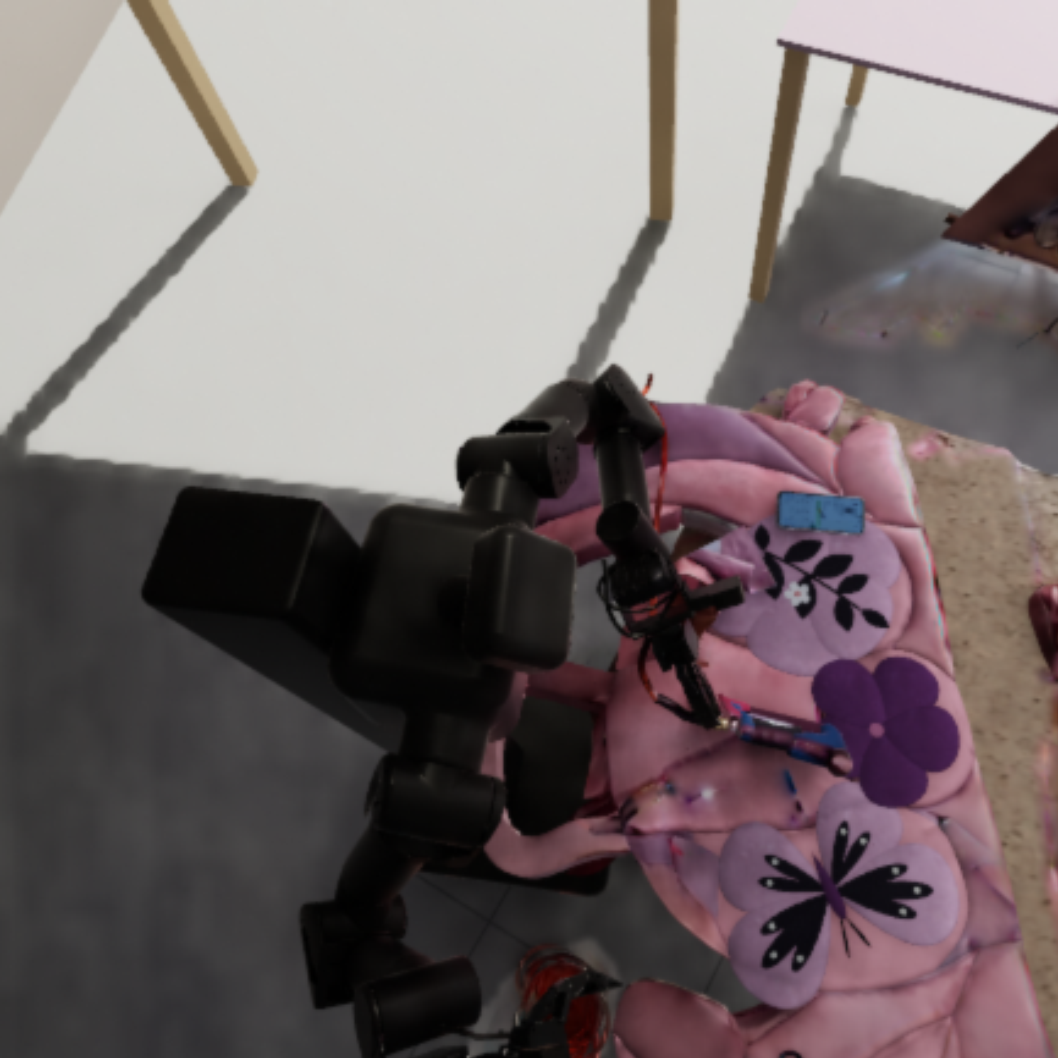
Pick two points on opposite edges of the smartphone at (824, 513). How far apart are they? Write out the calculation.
Actual size ~ 16.3 cm
Edges: (777, 509), (864, 517)
Apparent size = sqrt((864 - 777)**2 + (517 - 509)**2) = 87 px
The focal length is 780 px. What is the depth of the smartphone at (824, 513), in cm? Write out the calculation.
Distance from the camera = focal length * actual size / apparent size = 780 * 16.3 / 87 = 146.1 cm
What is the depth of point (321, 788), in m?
2.380
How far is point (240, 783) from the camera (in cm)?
239.5
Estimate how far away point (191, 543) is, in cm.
86.1
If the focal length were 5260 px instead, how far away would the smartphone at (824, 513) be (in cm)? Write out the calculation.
Distance from the camera = focal length * actual size / apparent size = 5260 * 16.3 / 87 = 985.5 cm
